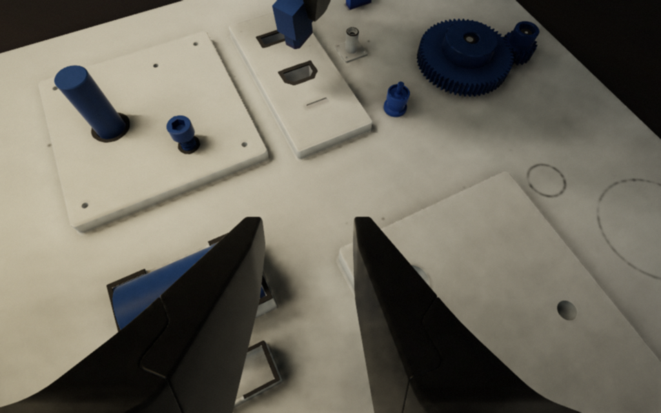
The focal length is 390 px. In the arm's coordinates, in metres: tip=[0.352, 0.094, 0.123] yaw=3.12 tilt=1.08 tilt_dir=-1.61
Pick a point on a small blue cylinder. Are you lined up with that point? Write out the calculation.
Small blue cylinder: pixel (66, 79)
Where the gripper would land if it went straight down: (315, 310)
Gap right in the image ≈ -0.124 m
Gap up in the image ≈ 0.103 m
Image right, in the arm's axes = (cos(yaw), sin(yaw)) = (cos(3.12), sin(3.12)) = (-1.000, 0.022)
Image up, in the arm's axes = (-sin(yaw), cos(yaw)) = (-0.022, -1.000)
Move = gap right × image right + gap up × image up = -0.124 × (-1.000, 0.022) + 0.103 × (-0.022, -1.000) = (0.122, -0.106) m
New position = tip + move = (0.352, 0.094) + (0.122, -0.106) = (0.474, -0.012) m
Distance to move = √(0.122² + (-0.106)²) = 0.162 m
Lined up (within 0.02 m)? 0.162 ≥ 0.02, so no
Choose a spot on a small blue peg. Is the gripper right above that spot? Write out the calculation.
Small blue peg: pixel (399, 91)
Where the gripper would land if it went straight down: (315, 310)
Gap right in the image ≈ 0.049 m
Gap up in the image ≈ 0.127 m
Image right, in the arm's axes = (cos(yaw), sin(yaw)) = (cos(3.12), sin(3.12)) = (-1.000, 0.022)
Image up, in the arm's axes = (-sin(yaw), cos(yaw)) = (-0.022, -1.000)
Move = gap right × image right + gap up × image up = 0.049 × (-1.000, 0.022) + 0.127 × (-0.022, -1.000) = (-0.052, -0.126) m
New position = tip + move = (0.352, 0.094) + (-0.052, -0.126) = (0.300, -0.032) m
Distance to move = √((-0.052)² + (-0.126)²) = 0.136 m
Lined up (within 0.02 m)? 0.136 ≥ 0.02, so no
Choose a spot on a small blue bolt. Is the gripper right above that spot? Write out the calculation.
Small blue bolt: pixel (181, 135)
Where the gripper would land if it went straight down: (315, 310)
Gap right in the image ≈ -0.072 m
Gap up in the image ≈ 0.087 m
Image right, in the arm's axes = (cos(yaw), sin(yaw)) = (cos(3.12), sin(3.12)) = (-1.000, 0.022)
Image up, in the arm's axes = (-sin(yaw), cos(yaw)) = (-0.022, -1.000)
Move = gap right × image right + gap up × image up = -0.072 × (-1.000, 0.022) + 0.087 × (-0.022, -1.000) = (0.070, -0.089) m
New position = tip + move = (0.352, 0.094) + (0.070, -0.089) = (0.422, 0.005) m
Distance to move = √(0.070² + (-0.089)²) = 0.113 m
Lined up (within 0.02 m)? 0.113 ≥ 0.02, so no
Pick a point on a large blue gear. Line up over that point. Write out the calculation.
Large blue gear: pixel (449, 50)
Where the gripper would land if it went straight down: (315, 310)
Gap right in the image ≈ 0.085 m
Gap up in the image ≈ 0.162 m
Image right, in the arm's axes = (cos(yaw), sin(yaw)) = (cos(3.12), sin(3.12)) = (-1.000, 0.022)
Image up, in the arm's axes = (-sin(yaw), cos(yaw)) = (-0.022, -1.000)
Move = gap right × image right + gap up × image up = 0.085 × (-1.000, 0.022) + 0.162 × (-0.022, -1.000) = (-0.089, -0.160) m
New position = tip + move = (0.352, 0.094) + (-0.089, -0.160) = (0.263, -0.066) m
Distance to move = √((-0.089)² + (-0.160)²) = 0.183 m
Lined up to begin with (within 0.02 m)? 0.183 ≥ 0.02, so no
